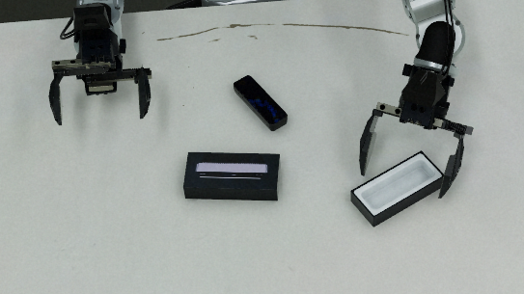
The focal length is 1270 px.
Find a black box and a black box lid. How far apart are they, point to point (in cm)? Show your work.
Black box: pixel (416, 174), depth ≈ 151.2 cm
Black box lid: pixel (254, 173), depth ≈ 150.3 cm
Difference in the image plane ≈ 19.3 cm
Depth difference = 151.2 − 150.3 = 0.9 cm
Distance = √(difference in the image plane² + depth difference²) = √(19.3² + 0.9²) = 19.3 cm
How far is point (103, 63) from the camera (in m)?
1.519
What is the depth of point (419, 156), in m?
1.507
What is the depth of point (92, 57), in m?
1.511
